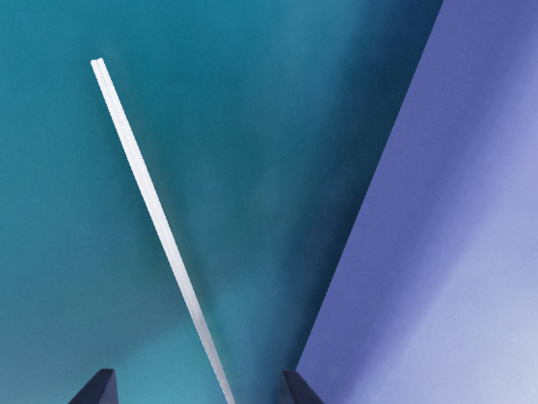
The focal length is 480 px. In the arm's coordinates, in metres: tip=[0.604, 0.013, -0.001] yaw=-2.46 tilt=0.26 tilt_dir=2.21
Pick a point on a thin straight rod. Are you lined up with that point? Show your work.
Thin straight rod: pixel (179, 277)
Where the gripper would land: (199, 320)
Gap right in the picture ≈ -0.003 m
Gap up in the picture ≈ 0.020 m
Picture right, in the arm's axes = (cos(yaw), sin(yaw)) = (cos(-2.46), sin(-2.46)) = (-0.777, -0.630)
Picture up, in the arm's axes = (-sin(yaw), cos(yaw)) = (0.630, -0.777)
Move = gap right × picture right + gap up × picture up = -0.003 × (-0.777, -0.630) + 0.020 × (0.630, -0.777) = (0.015, -0.014) m
Goal = tip + move = (0.604, 0.013) + (0.015, -0.014) = (0.619, -0.001) m
Distance to move = √(0.015² + (-0.014)²) = 0.021 m
Lined up (within 0.02 m)? 0.021 ≥ 0.02, so no
